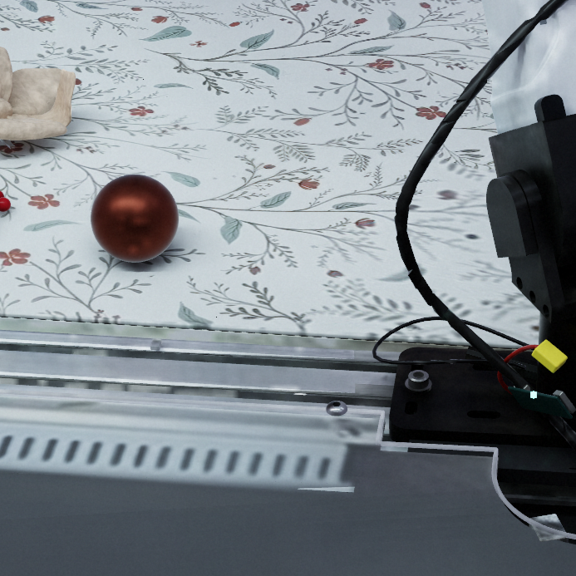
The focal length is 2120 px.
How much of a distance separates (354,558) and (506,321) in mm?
215

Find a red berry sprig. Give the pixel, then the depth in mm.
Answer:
(0, 199), 1214 mm

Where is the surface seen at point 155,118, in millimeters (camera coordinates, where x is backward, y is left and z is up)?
(-1315, 83, 105)

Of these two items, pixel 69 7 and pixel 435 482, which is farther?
pixel 69 7

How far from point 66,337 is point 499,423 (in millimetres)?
238

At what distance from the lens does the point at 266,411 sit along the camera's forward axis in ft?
3.423

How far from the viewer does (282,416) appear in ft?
3.383

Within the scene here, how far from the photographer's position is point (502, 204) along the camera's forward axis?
972 millimetres

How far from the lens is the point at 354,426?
102.3 cm

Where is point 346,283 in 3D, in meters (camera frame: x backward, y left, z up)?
(-1.143, -0.031, 0.003)

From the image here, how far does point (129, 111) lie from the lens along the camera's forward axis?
1324mm

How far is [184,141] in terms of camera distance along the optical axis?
1.288m

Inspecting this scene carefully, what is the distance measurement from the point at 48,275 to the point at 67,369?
9.4 centimetres

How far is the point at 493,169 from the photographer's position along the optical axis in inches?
49.14

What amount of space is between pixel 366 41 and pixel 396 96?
85mm

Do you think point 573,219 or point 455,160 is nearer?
point 573,219

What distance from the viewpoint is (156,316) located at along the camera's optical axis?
1.119 m

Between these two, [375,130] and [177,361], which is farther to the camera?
[375,130]
